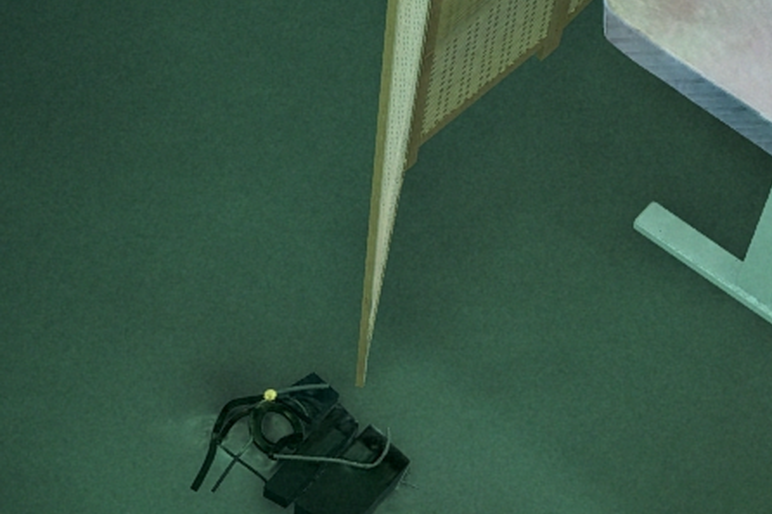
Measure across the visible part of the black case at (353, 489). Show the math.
Real size ≈ 11.2 cm
Opposite edges: (328, 467), (375, 508)
Apparent size = sqrt((375 - 328)^2 + (508 - 467)^2) = 62 px
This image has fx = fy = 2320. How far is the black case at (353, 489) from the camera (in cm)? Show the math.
Depth = focal length * real size / apparent size = 2320 * 11.2 / 62 = 419.1 cm
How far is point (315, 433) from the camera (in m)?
4.213
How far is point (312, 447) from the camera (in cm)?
419.6
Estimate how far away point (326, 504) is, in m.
4.118
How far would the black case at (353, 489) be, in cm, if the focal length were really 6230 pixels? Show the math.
Depth = focal length * real size / apparent size = 6230 * 11.2 / 62 = 1125.4 cm
